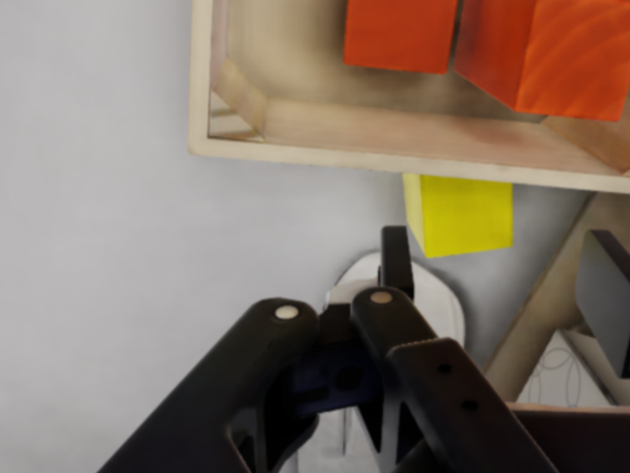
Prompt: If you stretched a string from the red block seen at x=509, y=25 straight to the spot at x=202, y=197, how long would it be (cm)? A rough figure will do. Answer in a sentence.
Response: The 3D distance between the red block seen at x=509, y=25 and the spot at x=202, y=197 comes to 12 cm.

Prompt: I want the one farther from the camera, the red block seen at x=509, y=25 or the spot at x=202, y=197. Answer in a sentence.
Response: Of the red block seen at x=509, y=25 and the spot at x=202, y=197, the one farther from the camera is the spot at x=202, y=197.

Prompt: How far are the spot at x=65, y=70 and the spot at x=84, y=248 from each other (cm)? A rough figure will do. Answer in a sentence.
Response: Taking depth into account, the spot at x=65, y=70 and the spot at x=84, y=248 are 6 cm apart.

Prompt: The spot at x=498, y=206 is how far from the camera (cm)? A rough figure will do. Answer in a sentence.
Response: As far as I can tell, the spot at x=498, y=206 is 19 cm from the camera.

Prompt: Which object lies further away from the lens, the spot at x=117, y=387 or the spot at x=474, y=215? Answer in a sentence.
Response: Of the two, the spot at x=117, y=387 and the spot at x=474, y=215, the farther is the spot at x=117, y=387.

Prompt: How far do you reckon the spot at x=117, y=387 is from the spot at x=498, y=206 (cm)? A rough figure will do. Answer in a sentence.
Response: The estimated distance from the spot at x=498, y=206 to the spot at x=117, y=387 is 16 cm.

